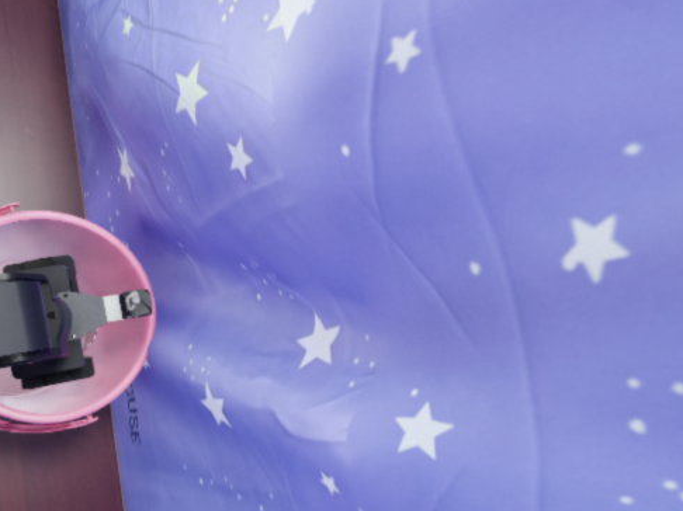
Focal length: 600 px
(1) Is the surface at (65, 459) less than 16 inches from the camera? (yes/no)
Solution: No
(2) hey which is further back, the surface at (89, 447) or the surface at (94, 235)
Solution: The surface at (89, 447)
(3) distance from camera to the surface at (4, 181)? Roughly is fine.
Solution: 29 inches
(4) Estimate the distance from the camera to the surface at (93, 489). Roughly is fine.
Solution: 29 inches
(5) From where this photo was taken, how far away is the surface at (59, 173)? Roughly is fine.
Solution: 31 inches
(6) Distance of the surface at (10, 38) from the lens? Roughly is fine.
Solution: 31 inches
(7) Length of the straight line joining the surface at (59, 173) and the surface at (10, 38)? Roughly is fine.
Solution: 7 inches
(8) Distance from the surface at (89, 447) to the surface at (4, 181)? Roughly is fine.
Solution: 14 inches
